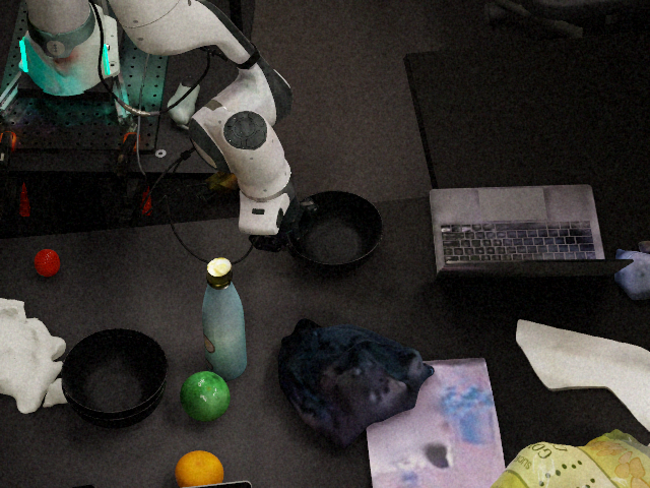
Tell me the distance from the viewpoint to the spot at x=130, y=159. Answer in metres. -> roughly 3.16m
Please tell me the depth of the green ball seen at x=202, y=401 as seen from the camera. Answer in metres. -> roughly 2.81m
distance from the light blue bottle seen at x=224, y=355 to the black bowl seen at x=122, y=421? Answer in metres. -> roughly 0.20m
